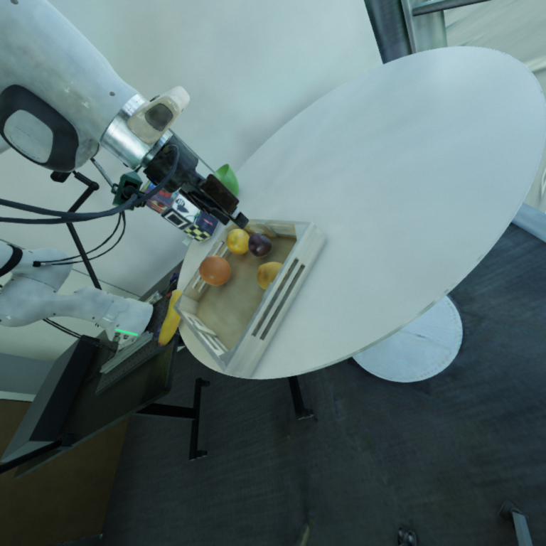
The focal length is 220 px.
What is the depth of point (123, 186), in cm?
26.1
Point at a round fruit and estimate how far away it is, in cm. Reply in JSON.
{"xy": [236, 238], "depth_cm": 52.1}
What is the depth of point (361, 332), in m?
0.289
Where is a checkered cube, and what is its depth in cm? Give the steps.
Position in the image: (200, 227)
Edges: (191, 224), (208, 238)
Span in pixels = √((208 - 191)² + (238 - 224)²) = 22 px
Physical span ≈ 7.1 cm
Distance from the camera = focal length · physical span / span in pixels = 220 · 7.1 / 22 = 71.0 cm
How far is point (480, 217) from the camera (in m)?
0.267
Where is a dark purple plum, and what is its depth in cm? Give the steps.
Position in the image: (264, 247)
Edges: (250, 236), (267, 254)
Span in pixels = √((267 - 250)² + (254 - 236)²) = 25 px
Physical span ≈ 5.3 cm
Distance from the camera = focal length · physical span / span in pixels = 220 · 5.3 / 25 = 46.6 cm
